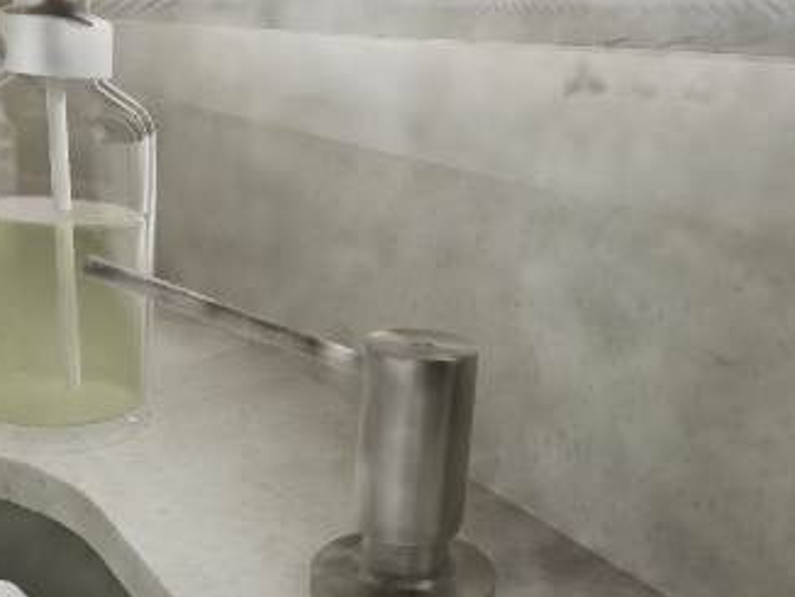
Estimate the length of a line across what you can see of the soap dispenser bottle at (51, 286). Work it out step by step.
True size ~ 12.5 cm
Edges: (51, 76), (51, 452)
Apparent size = 452 - 76 = 376 px
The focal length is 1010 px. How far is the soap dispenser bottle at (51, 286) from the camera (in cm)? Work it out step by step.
Depth = focal length * true size / apparent size = 1010 * 12.5 / 376 = 33.6 cm
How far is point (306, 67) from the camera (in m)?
0.45
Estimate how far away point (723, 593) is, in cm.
28.4
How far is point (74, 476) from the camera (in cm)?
33.4
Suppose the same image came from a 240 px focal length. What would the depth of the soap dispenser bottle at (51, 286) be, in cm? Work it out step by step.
Depth = focal length * true size / apparent size = 240 * 12.5 / 376 = 8.0 cm
